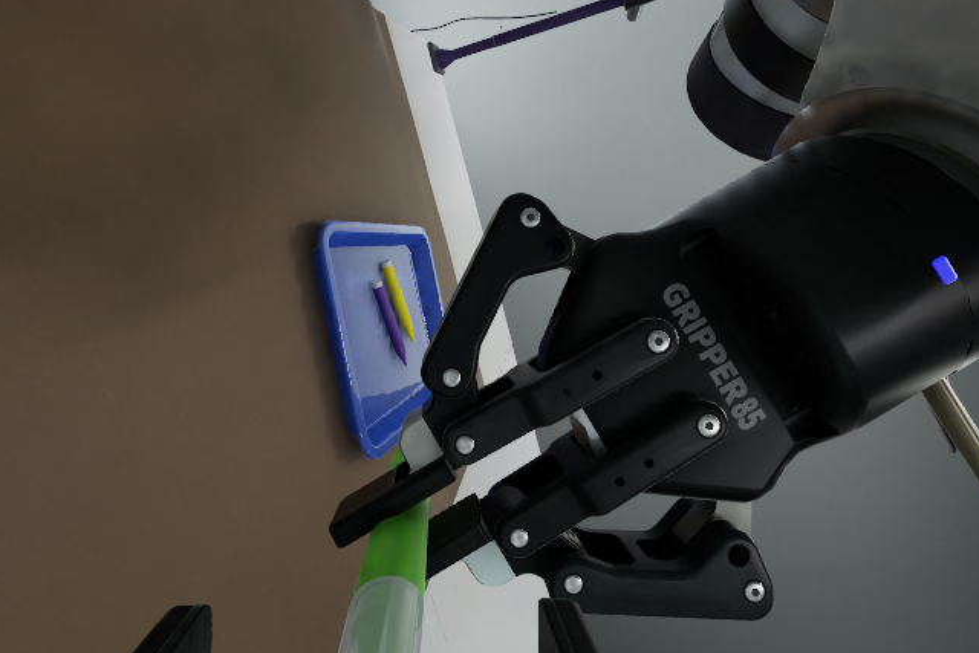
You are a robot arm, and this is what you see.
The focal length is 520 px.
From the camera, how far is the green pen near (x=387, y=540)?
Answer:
around 12.6 cm
